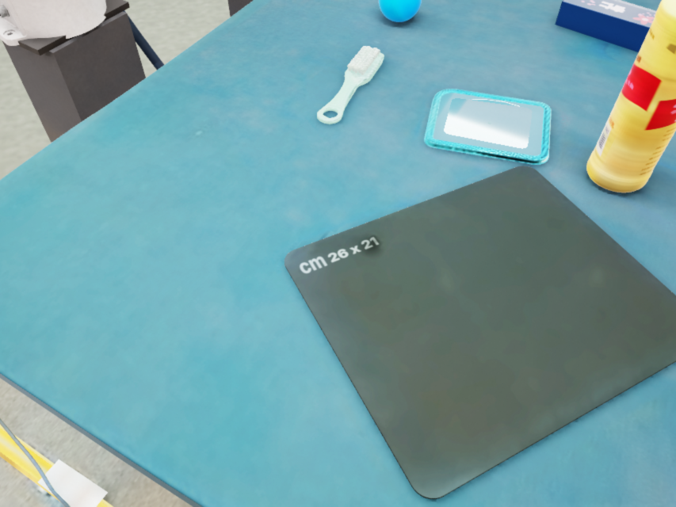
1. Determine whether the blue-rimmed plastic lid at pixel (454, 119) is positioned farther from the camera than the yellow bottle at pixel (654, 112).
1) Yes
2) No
1
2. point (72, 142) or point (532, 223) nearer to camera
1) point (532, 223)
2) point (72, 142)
1
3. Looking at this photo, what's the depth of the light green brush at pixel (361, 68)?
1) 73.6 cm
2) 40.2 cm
1
